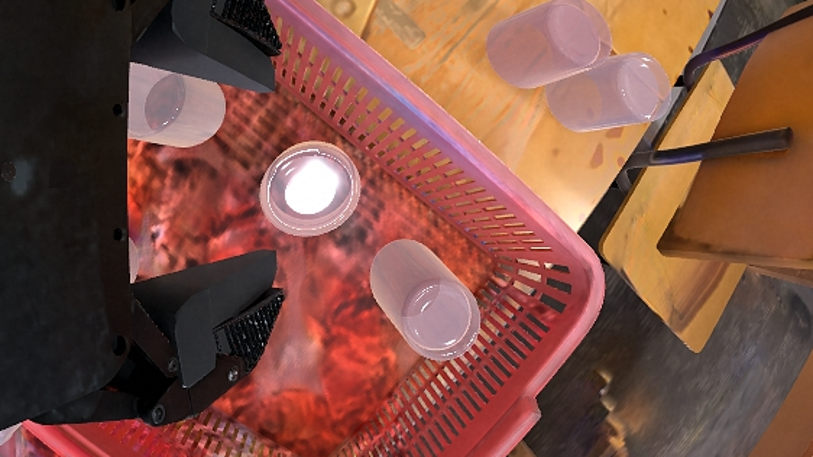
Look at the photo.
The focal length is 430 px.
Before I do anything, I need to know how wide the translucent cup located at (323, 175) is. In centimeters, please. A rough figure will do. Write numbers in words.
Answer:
Five centimetres.
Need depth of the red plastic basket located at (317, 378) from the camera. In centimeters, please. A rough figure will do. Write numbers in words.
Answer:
Thirty-one centimetres.
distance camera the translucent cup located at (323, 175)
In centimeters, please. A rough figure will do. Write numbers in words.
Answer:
Twenty-two centimetres.
